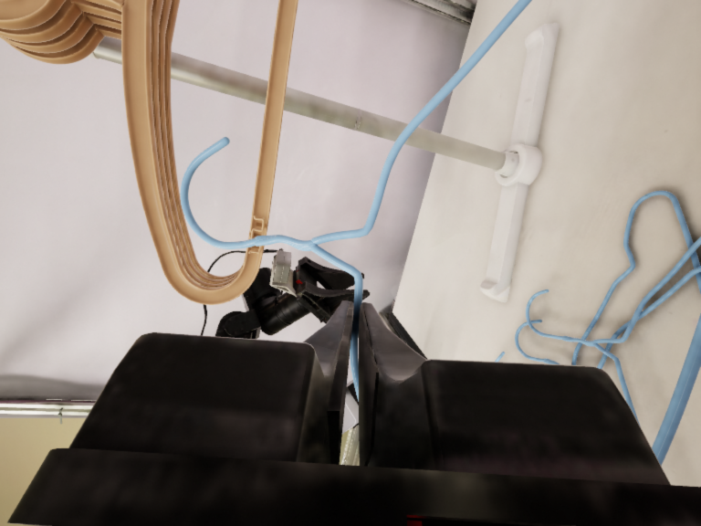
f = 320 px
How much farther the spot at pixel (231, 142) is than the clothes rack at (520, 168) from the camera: 0.259 m.
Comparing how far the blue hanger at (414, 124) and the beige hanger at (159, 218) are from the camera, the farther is the beige hanger.
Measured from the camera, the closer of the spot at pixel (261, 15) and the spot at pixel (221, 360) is the spot at pixel (221, 360).
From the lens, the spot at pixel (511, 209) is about 0.435 m away.
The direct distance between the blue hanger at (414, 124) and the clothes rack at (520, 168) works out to 0.352 m.
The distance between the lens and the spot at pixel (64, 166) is 0.629 m.
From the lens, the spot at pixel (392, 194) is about 0.793 m away.
